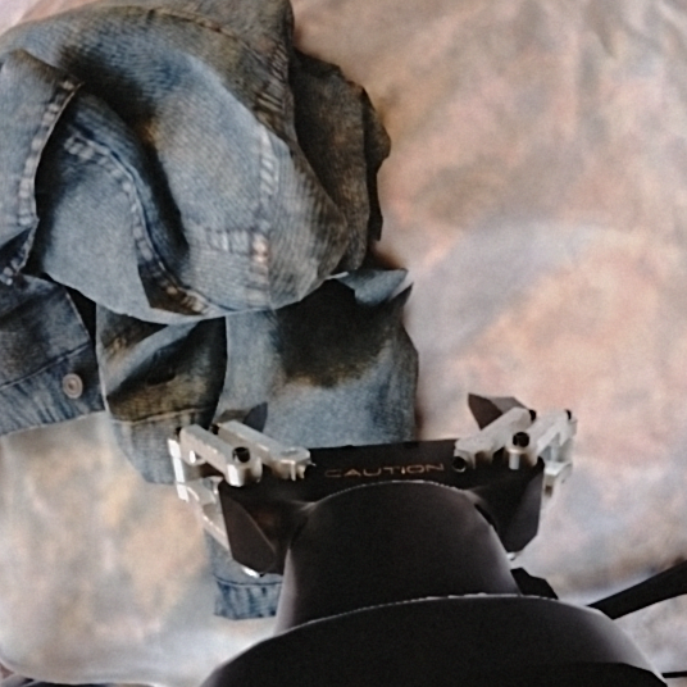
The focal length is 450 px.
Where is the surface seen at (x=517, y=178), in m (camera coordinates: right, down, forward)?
(0.118, -0.110, 0.277)

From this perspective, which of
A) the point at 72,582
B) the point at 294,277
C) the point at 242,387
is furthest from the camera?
the point at 72,582

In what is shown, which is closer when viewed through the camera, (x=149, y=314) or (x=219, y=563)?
(x=149, y=314)

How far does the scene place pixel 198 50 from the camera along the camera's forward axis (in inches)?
6.21

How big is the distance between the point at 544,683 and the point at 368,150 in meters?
0.28

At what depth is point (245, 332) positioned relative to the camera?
0.795ft

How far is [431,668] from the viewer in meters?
0.03

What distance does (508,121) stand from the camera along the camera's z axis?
0.928ft

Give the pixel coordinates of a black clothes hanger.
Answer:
[683,578]

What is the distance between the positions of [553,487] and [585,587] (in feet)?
0.82

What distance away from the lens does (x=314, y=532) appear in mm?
84

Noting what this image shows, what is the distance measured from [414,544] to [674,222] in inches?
14.60

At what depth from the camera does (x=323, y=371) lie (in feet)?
0.80

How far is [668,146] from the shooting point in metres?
0.30

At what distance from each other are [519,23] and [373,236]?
0.25 m

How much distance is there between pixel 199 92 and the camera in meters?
0.17

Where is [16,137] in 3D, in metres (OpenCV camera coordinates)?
(-0.140, -0.082, 0.142)

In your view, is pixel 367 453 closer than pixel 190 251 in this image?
Yes
